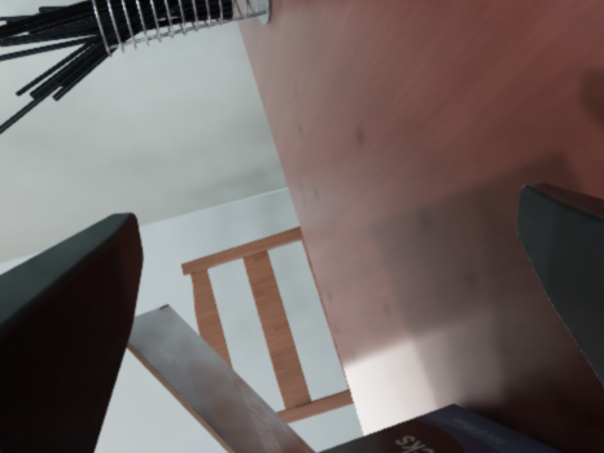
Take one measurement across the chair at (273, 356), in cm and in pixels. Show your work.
Real size ≈ 40.4 cm
Opposite edges: (239, 246), (293, 421)
Size in the image = √((293 - 239)² + (421 - 246)²) = 183 px
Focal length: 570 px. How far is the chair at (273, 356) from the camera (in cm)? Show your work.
Distance from the camera = focal length · real size / size in the image = 570 · 40.4 / 183 = 125.8 cm
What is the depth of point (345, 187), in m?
0.46
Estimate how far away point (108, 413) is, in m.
1.70
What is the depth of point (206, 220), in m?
1.92
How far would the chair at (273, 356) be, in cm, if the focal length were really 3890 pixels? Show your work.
Distance from the camera = focal length · real size / size in the image = 3890 · 40.4 / 183 = 858.8 cm
